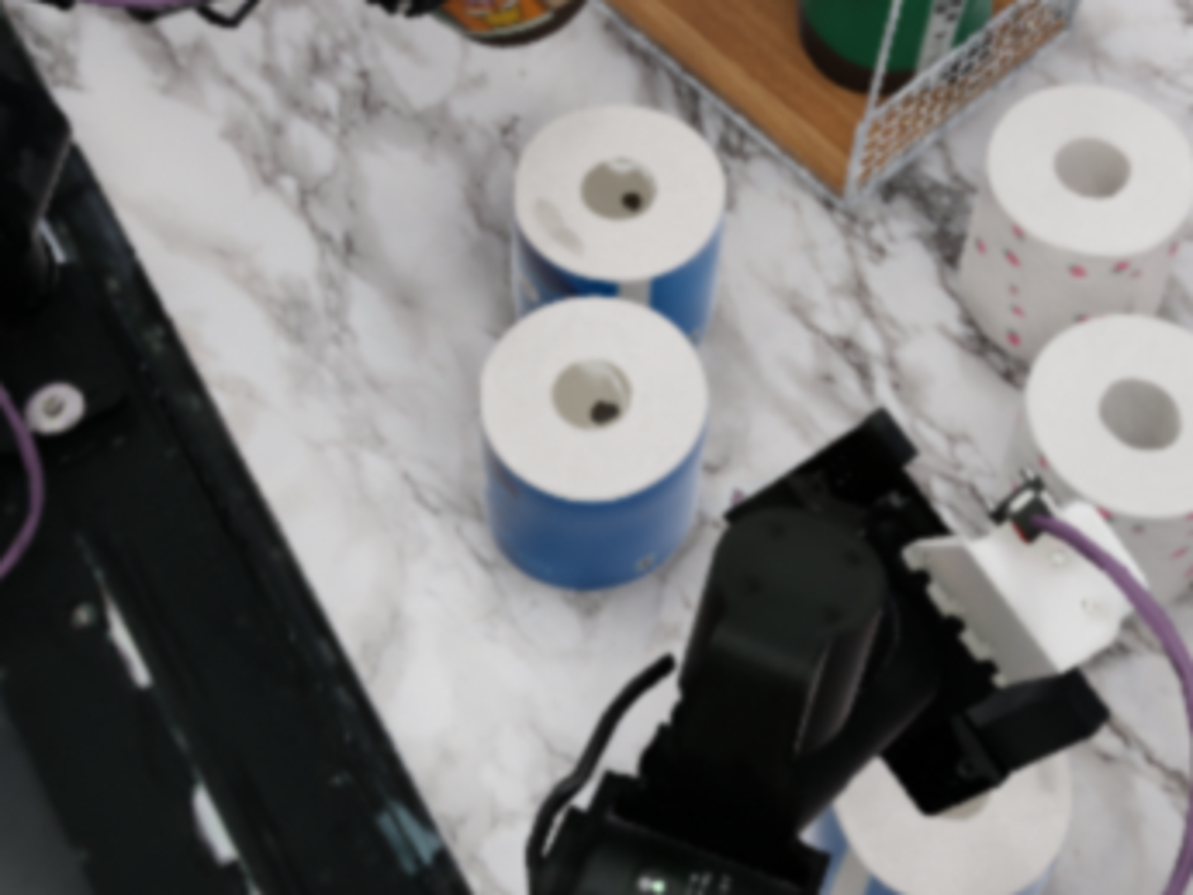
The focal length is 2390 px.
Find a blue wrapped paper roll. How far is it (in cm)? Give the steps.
Position in the image: (617, 488)
Endpoints: (593, 298), (593, 590)
Apparent size = 590 − 298 = 292 px
Actual size ≈ 14.6 cm
Depth = focal length × actual size ÷ apparent size = 2390 × 14.6 ÷ 292 = 119.5 cm
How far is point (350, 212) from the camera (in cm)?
132.0
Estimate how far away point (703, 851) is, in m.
0.770
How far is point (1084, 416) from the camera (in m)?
1.152
